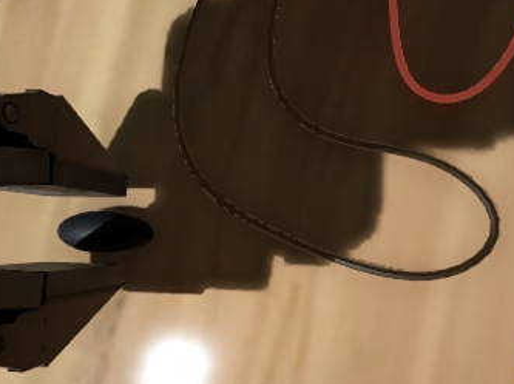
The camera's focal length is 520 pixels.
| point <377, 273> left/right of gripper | Right |
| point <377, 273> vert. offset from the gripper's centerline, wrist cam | Down by 0.014 m |
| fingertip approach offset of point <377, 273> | 0.014 m |
